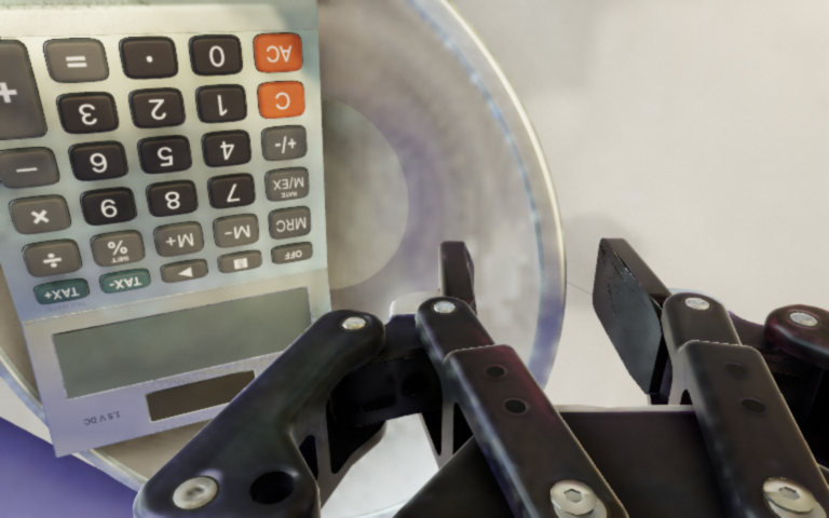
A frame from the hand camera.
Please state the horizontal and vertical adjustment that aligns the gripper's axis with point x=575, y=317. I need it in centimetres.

right: 3.0, down: 4.4

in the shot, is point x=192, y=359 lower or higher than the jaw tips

lower

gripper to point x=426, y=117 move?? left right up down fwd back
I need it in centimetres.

left: 2.8, up: 3.2, forward: 5.5

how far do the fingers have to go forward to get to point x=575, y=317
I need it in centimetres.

4.9

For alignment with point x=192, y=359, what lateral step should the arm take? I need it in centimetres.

left: 11.0

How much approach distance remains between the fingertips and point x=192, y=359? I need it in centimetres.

2.3

